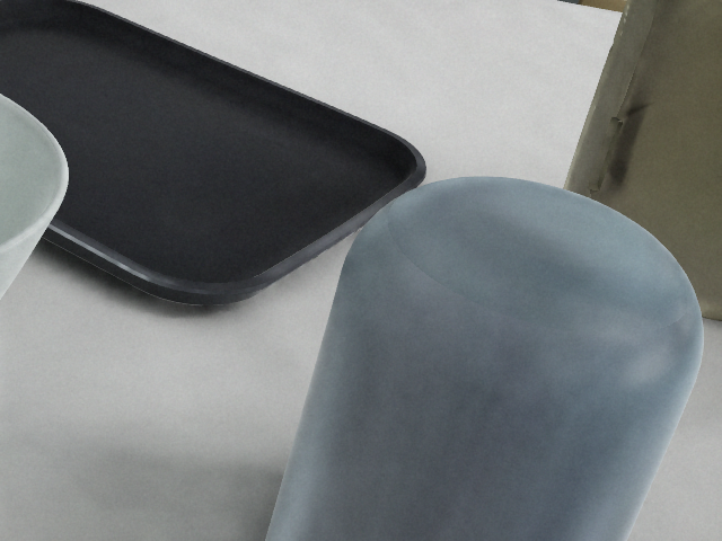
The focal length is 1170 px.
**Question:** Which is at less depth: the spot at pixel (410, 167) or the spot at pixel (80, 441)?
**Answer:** spot at pixel (80, 441)

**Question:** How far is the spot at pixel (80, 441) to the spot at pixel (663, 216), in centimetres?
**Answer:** 20.8

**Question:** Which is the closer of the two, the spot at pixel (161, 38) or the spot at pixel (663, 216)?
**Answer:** spot at pixel (663, 216)

